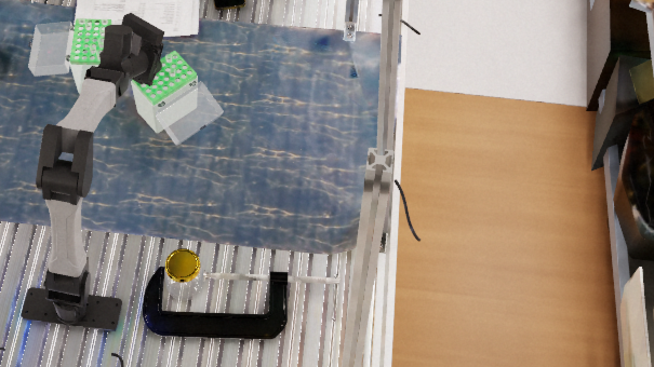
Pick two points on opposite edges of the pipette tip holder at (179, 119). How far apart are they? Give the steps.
True size ≈ 15.3 cm
Edges: (145, 120), (197, 82)
Apparent size = √((197 − 145)² + (120 − 82)²) = 64 px
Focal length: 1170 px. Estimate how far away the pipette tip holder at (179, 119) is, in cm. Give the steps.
Distance from the camera = focal length × true size ÷ apparent size = 1170 × 15.3 ÷ 64 = 279.7 cm
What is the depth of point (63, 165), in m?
2.157
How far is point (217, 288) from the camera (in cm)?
243.5
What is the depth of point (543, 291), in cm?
322.3
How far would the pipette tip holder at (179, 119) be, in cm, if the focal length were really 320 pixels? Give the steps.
Distance from the camera = focal length × true size ÷ apparent size = 320 × 15.3 ÷ 64 = 76.5 cm
